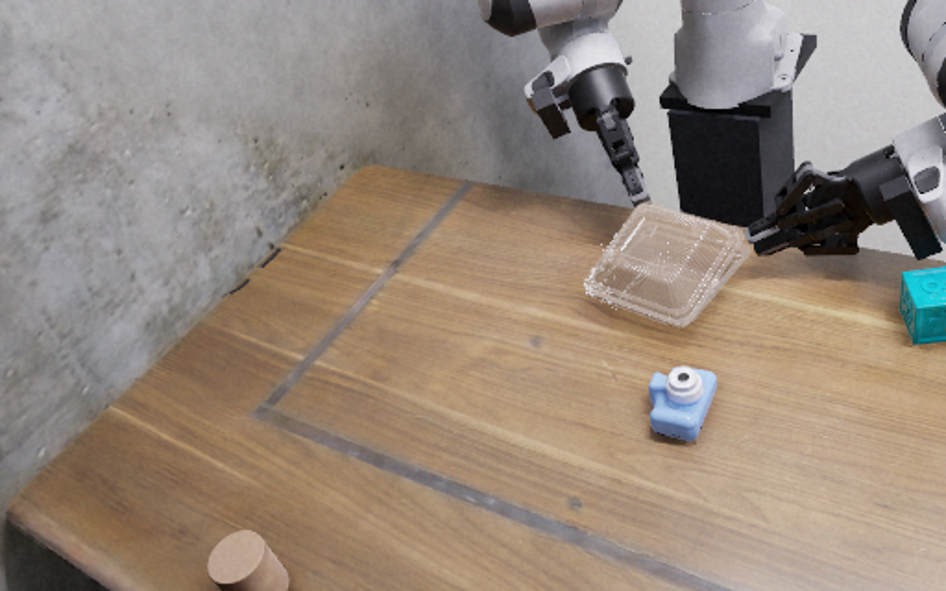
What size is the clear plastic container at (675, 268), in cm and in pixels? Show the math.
Physical size ≈ 13.1 cm
Edge pixels: (631, 312), (702, 218)
Apparent size = sqrt((702 - 631)^2 + (312 - 218)^2) = 118 px
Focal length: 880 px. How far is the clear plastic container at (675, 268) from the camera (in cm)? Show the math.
Distance from the camera = focal length * physical size / apparent size = 880 * 13.1 / 118 = 97.7 cm
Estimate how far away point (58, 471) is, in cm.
109.4
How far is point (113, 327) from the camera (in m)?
1.155
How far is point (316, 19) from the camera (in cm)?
131.4
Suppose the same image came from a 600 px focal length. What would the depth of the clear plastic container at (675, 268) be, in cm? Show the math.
Distance from the camera = focal length * physical size / apparent size = 600 * 13.1 / 118 = 66.6 cm
